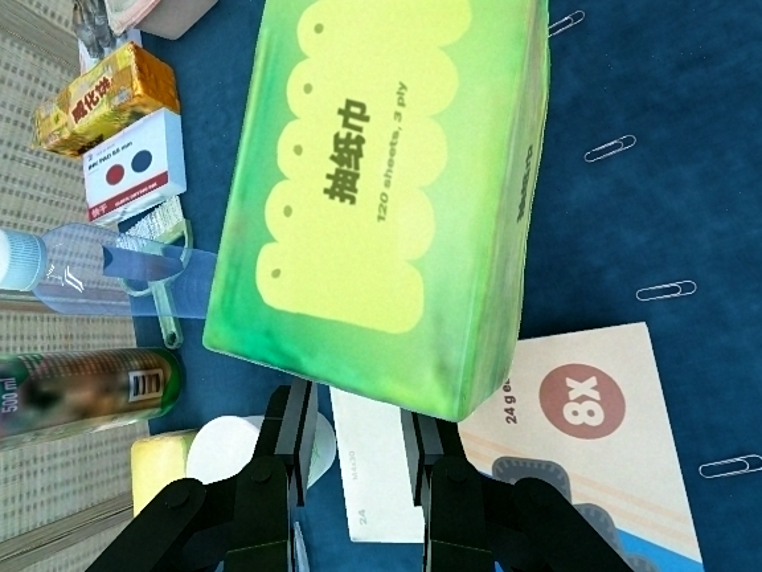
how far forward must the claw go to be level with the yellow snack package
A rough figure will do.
Approximately 33 cm
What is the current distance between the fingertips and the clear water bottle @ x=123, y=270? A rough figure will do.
Approximately 18 cm
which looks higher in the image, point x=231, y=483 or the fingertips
The fingertips
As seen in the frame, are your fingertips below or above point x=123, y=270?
Below
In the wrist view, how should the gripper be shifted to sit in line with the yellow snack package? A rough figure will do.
27 cm to the left, then 8 cm up
